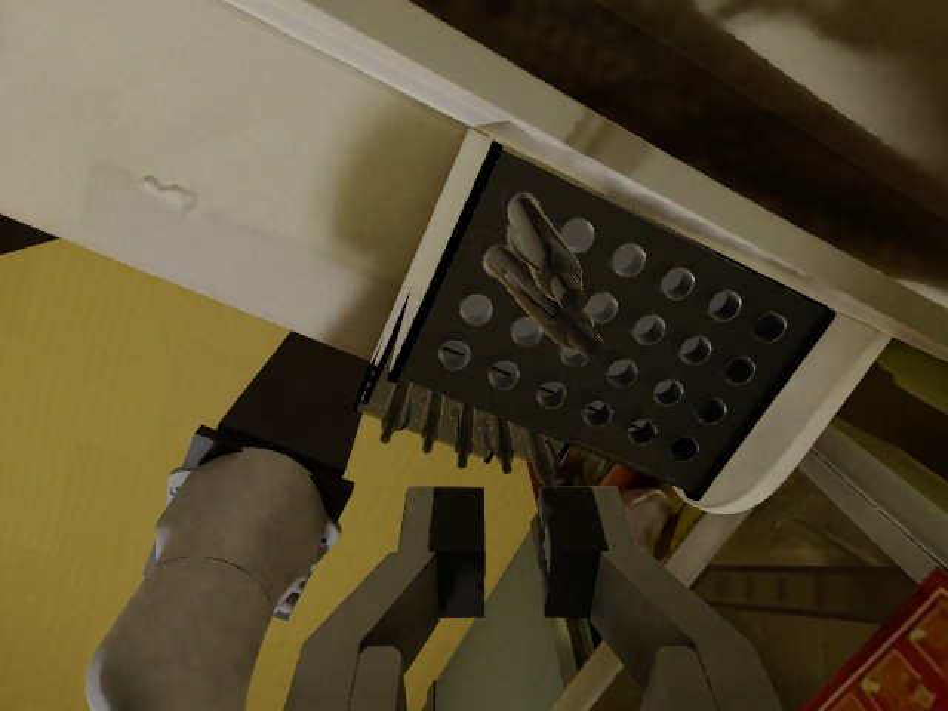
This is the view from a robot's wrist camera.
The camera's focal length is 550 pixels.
[INFO] left-right and up-down from the gripper axis to the slender cylinder at (566, 271): right by 0.012 metres; up by 0.040 metres
[INFO] the surface at (199, 671) lateral displacement from the gripper axis: left by 0.190 metres
[INFO] the surface at (89, 686) sideways correction: left by 0.272 metres
[INFO] Wrist-cam up/down from the gripper's centerline toward the surface at (89, 686): down
[INFO] fingertip-to-surface at (597, 424) distance: 0.116 metres
[INFO] Cam view up-or-down from the tool axis for the surface at (199, 671): down
